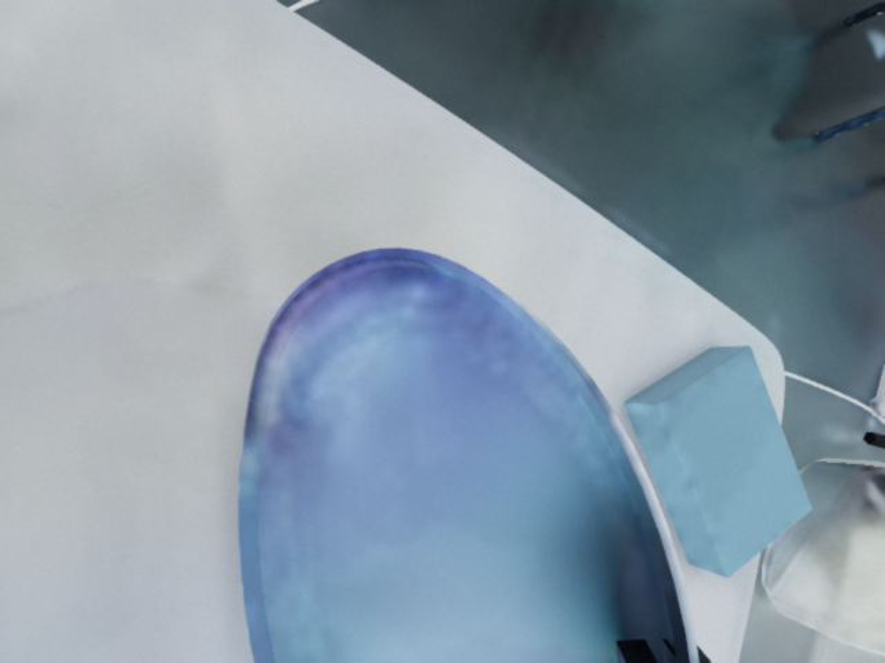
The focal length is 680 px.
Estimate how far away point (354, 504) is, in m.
0.305
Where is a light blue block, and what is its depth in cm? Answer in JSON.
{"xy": [716, 455], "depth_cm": 46.8}
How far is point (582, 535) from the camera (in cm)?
20.4
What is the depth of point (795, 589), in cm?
142.8
